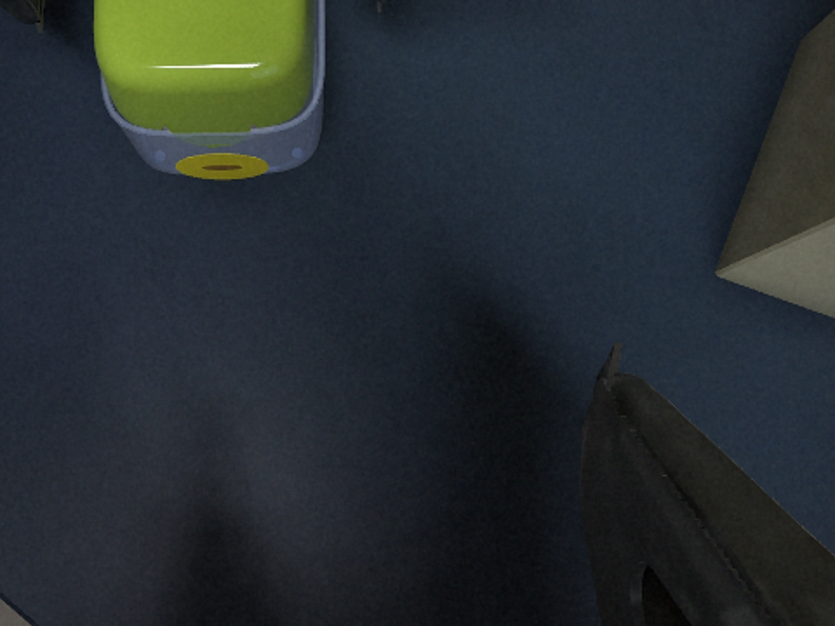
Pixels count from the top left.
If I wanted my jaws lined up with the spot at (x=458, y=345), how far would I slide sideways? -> Something like 1.5 inches to the right.
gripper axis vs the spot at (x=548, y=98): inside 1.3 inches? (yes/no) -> no
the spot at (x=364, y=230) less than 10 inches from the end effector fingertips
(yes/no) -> yes
